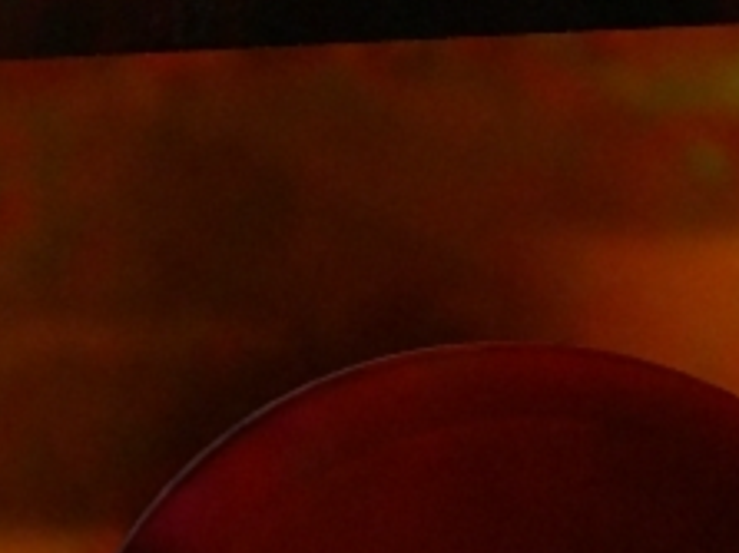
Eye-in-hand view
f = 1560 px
What depth would a depth sensor at the camera report for point (697, 203) in cm?
It's roughly 10.0 cm from the lens.
Where along the depth axis is point (485, 296), counting from the camera in cm?
Depth: 9.7 cm.
Tell me the distance from the camera to point (624, 240). Answer in cm.
Looks like 9.9 cm.
Estimate the camera's range to point (8, 306). Answer in cm.
About 9.3 cm from the camera.
What's the distance to point (263, 51) from the camera position in cm?
9.6 cm, roughly.
Given 5 cm, is point (697, 170) nearer the camera than that? Write 1 for yes and 0 for no.
0
What distance separates point (137, 100) from the camera in cm?
About 9.5 cm from the camera.
In the actual world, point (485, 296) is how far from point (137, 100) in cm?
About 2.4 cm.
